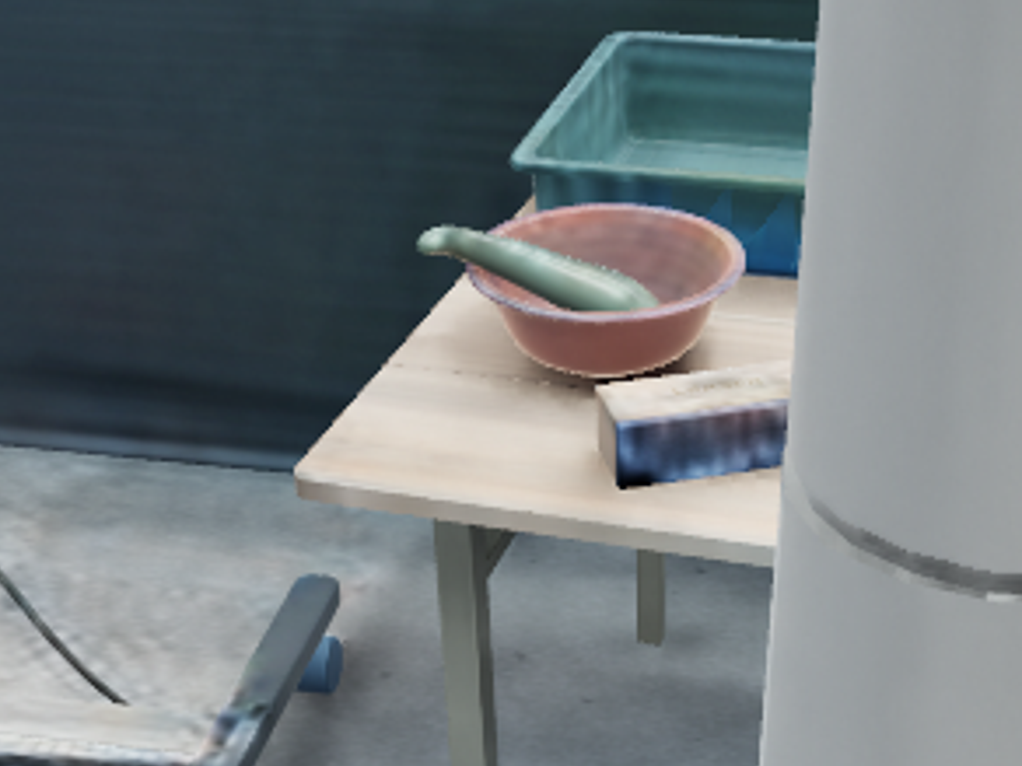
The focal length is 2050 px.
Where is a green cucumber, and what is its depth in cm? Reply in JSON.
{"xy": [540, 271], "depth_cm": 120.8}
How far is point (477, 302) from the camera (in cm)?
131.6
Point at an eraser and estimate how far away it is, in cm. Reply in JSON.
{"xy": [645, 438], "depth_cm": 109.6}
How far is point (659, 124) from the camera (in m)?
1.536
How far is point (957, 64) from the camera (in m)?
0.539
